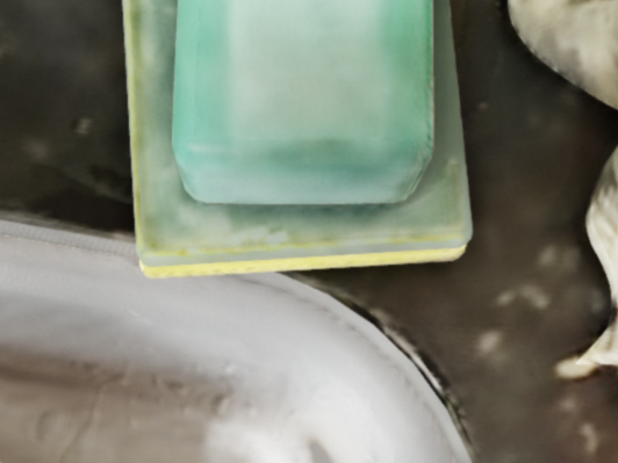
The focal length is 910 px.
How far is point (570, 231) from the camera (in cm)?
24.7
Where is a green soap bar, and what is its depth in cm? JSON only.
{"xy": [270, 48], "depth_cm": 19.0}
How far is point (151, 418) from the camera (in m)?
0.354
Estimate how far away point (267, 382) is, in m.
0.345
